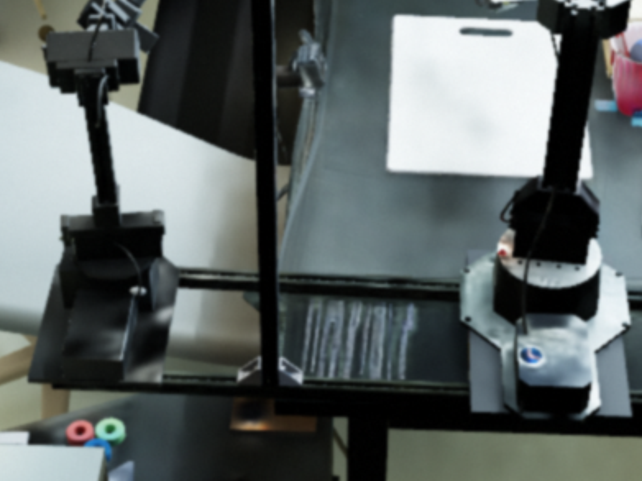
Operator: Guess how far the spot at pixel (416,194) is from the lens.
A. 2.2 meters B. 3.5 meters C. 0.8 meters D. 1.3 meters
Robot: A. 2.2 meters
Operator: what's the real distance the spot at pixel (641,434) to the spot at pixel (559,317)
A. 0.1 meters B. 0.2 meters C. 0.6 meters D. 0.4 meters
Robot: B. 0.2 meters
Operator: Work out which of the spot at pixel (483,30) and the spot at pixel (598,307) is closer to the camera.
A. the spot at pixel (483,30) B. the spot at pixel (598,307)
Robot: B. the spot at pixel (598,307)
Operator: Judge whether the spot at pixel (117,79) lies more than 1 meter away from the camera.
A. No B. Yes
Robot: B. Yes
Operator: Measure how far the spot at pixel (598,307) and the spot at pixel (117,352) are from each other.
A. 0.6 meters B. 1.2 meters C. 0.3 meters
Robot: A. 0.6 meters
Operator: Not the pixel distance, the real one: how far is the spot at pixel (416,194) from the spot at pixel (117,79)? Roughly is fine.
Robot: 0.6 meters
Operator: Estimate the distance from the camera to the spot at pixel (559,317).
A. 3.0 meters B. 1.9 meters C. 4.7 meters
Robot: B. 1.9 meters
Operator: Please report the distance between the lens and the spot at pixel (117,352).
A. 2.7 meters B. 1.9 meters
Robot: B. 1.9 meters
